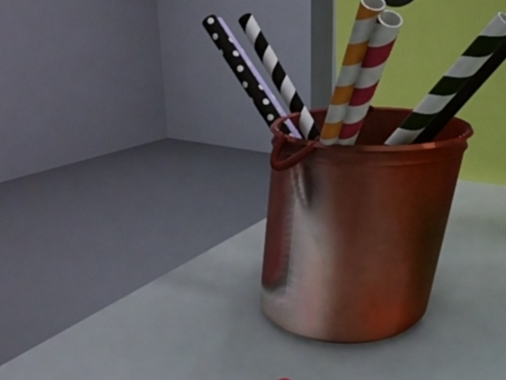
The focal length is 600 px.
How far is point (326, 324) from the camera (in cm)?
29.7
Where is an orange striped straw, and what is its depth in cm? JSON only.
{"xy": [335, 111], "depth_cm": 25.0}
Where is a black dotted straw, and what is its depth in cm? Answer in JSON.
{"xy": [225, 44], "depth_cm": 32.7}
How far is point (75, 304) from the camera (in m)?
1.892
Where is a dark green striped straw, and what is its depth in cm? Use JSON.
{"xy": [469, 60], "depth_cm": 23.7}
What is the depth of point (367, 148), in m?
0.260
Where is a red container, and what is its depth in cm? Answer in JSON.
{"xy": [369, 236], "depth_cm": 27.7}
